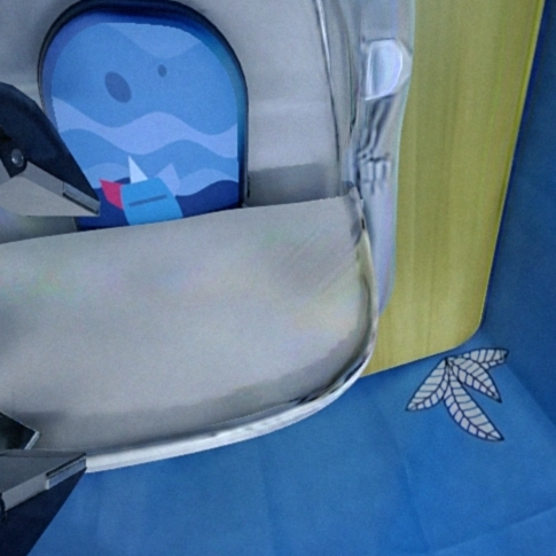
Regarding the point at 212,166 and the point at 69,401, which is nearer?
the point at 69,401

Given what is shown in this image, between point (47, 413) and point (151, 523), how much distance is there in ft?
1.24

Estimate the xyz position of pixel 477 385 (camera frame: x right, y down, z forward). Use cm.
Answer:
(24.5, 13.3, 50.6)

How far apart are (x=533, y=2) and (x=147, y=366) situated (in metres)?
0.35

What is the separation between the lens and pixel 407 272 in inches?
17.50

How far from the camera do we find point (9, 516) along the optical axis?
10.5 centimetres

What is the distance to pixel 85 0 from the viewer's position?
20.4 centimetres

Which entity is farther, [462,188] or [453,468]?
[453,468]

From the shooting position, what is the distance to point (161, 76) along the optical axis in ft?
0.69

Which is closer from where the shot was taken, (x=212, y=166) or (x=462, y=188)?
(x=212, y=166)

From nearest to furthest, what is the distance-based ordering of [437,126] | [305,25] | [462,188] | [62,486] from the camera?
[62,486] → [305,25] → [437,126] → [462,188]

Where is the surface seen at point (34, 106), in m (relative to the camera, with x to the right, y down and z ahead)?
(-0.066, -0.046, 0.120)

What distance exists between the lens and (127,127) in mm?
223

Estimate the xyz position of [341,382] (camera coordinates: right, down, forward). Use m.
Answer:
(0.033, 0.055, 0.217)

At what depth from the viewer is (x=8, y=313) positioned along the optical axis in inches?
8.97

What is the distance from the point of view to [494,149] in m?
0.37

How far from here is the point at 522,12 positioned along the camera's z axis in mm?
303

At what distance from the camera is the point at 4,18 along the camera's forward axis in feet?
0.73

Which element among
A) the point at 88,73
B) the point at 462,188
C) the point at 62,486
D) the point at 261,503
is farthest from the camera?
the point at 261,503

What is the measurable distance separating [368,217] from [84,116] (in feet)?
0.67

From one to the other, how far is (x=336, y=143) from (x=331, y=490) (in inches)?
15.22

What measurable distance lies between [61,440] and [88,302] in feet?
0.23

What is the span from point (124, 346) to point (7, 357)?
0.06 m
